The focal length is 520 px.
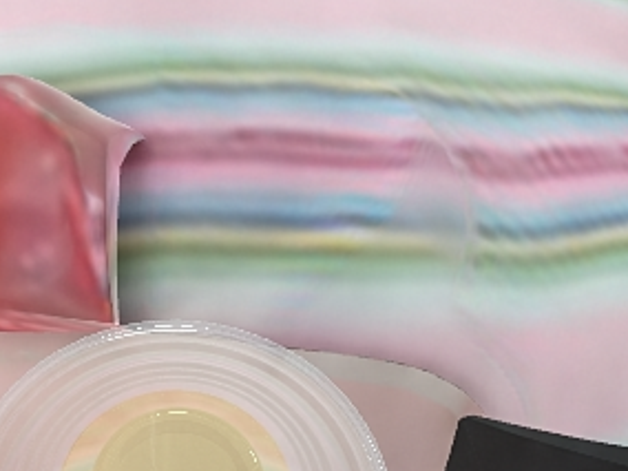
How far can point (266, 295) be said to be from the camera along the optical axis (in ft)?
0.51

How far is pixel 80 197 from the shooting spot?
11.5cm

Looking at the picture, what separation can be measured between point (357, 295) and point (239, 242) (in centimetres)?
3.9

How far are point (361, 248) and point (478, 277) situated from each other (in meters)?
0.04

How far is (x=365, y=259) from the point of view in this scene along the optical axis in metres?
0.16

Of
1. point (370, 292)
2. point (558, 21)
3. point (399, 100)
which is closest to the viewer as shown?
point (370, 292)

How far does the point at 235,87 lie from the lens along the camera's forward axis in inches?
6.96

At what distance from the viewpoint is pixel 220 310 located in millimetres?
152

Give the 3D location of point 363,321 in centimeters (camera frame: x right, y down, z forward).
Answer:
(1.6, 2.6, 15.9)

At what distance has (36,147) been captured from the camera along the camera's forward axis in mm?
117

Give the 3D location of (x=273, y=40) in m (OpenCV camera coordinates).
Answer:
(-0.013, -0.074, 0.189)

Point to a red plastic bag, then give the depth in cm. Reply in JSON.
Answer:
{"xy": [25, 213], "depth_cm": 11.8}

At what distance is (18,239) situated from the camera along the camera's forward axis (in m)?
0.12

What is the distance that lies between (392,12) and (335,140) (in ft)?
0.27

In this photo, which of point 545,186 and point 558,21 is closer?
point 545,186

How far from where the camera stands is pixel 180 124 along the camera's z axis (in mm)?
166

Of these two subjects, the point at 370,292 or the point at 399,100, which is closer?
the point at 370,292
